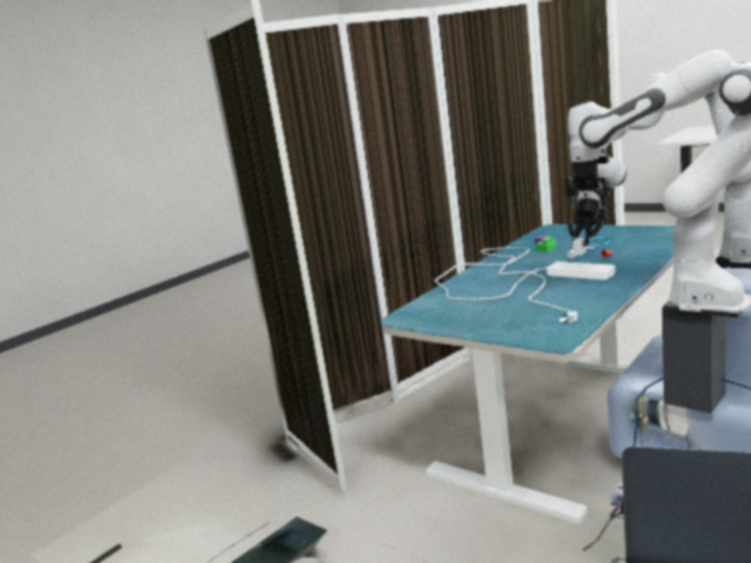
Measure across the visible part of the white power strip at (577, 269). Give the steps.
Physical span ~ 24.2 cm
Opposite edges: (545, 268), (614, 272)
Apparent span = sqrt((614 - 545)**2 + (272 - 268)**2) = 69 px
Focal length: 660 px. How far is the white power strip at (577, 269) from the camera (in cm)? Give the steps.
Depth = focal length * physical span / apparent span = 660 * 24.2 / 69 = 231.5 cm
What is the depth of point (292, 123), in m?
2.671
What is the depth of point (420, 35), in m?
2.975
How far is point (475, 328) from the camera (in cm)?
209.6
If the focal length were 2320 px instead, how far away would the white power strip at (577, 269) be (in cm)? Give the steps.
Depth = focal length * physical span / apparent span = 2320 * 24.2 / 69 = 813.7 cm
